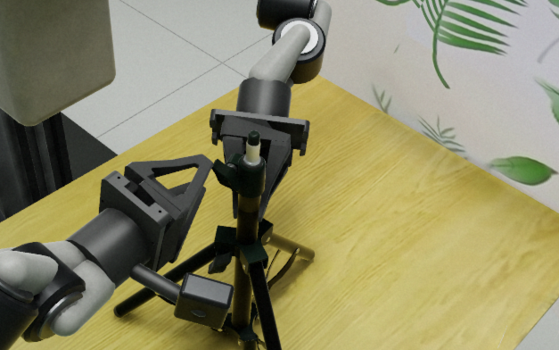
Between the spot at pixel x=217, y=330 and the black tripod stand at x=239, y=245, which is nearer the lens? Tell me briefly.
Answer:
The black tripod stand at x=239, y=245 is nearer the lens.
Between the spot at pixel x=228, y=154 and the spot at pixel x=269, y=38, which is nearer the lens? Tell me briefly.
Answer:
The spot at pixel x=228, y=154 is nearer the lens.
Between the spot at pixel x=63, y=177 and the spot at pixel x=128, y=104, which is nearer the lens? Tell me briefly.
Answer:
The spot at pixel x=63, y=177 is nearer the lens.
